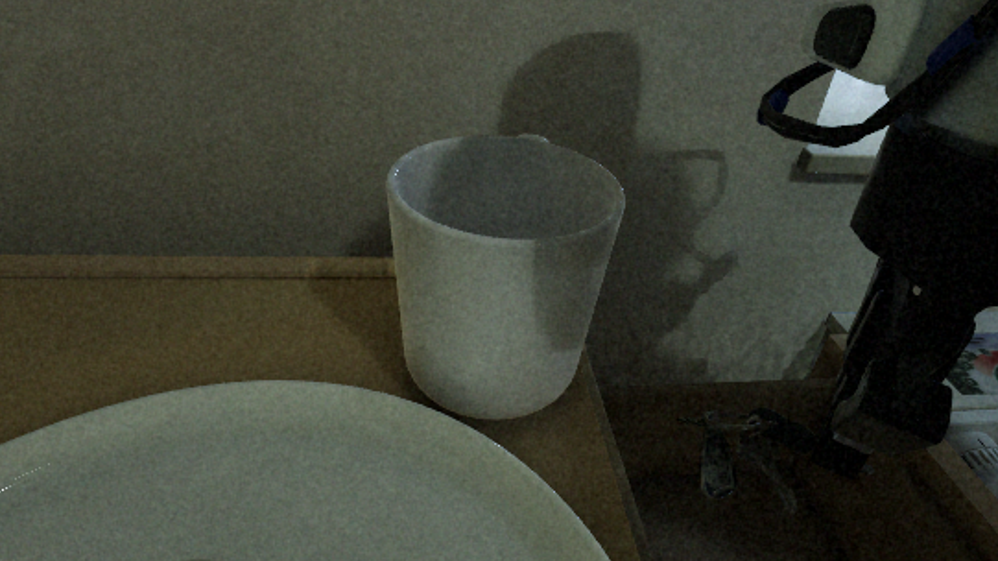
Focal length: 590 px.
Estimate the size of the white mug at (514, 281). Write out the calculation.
True size: about 12.3 cm
Edges: (499, 136), (529, 415)
Apparent size = sqrt((529 - 499)^2 + (415 - 136)^2) = 281 px
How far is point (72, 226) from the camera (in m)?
0.420
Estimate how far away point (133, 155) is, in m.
0.399
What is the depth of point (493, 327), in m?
0.215
